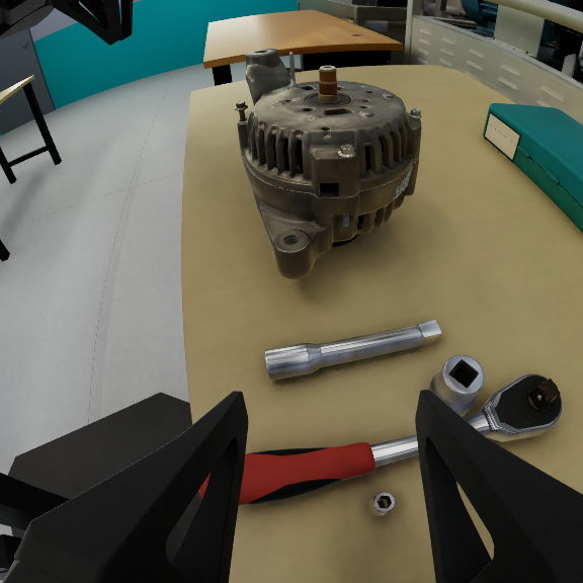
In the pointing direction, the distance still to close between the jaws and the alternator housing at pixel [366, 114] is 0.17 m.
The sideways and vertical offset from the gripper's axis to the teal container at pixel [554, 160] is 0.26 m right and 0.06 m up.
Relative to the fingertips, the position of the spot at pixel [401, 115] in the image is higher.
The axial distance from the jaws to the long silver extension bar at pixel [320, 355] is 0.11 m.
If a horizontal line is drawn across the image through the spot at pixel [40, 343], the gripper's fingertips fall below it.
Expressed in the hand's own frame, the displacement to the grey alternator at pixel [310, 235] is 0.02 m left, 0.00 m up and 0.16 m forward.
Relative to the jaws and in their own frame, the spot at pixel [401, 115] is 0.05 m right, 0.09 m up and 0.18 m forward.
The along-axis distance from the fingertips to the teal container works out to 0.30 m.
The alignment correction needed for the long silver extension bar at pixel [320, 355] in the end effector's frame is 0.01 m left and 0.06 m down.
